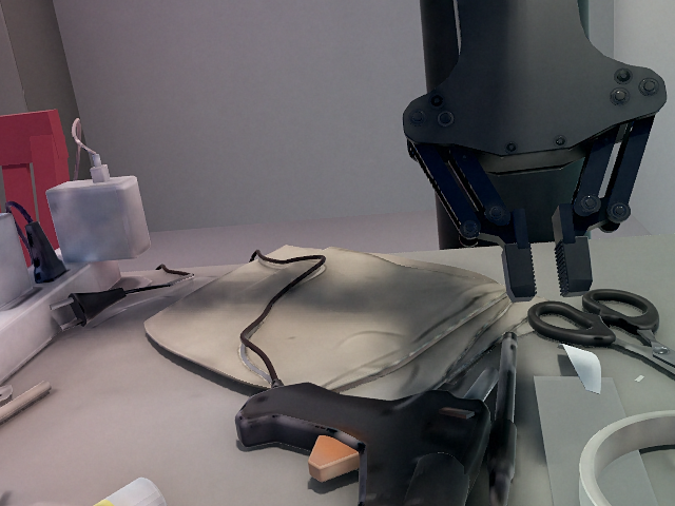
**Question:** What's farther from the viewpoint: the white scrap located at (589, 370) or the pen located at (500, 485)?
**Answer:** the white scrap

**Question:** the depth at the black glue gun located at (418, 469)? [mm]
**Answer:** around 243 millimeters

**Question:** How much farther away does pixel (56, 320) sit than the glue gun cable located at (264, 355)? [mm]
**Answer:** around 113 millimeters

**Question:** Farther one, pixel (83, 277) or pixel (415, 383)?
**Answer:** pixel (83, 277)

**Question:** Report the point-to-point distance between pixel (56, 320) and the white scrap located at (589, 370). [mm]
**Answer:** around 335 millimeters

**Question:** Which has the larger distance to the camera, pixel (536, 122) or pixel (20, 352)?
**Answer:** pixel (20, 352)

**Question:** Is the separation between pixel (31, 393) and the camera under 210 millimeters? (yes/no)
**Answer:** no

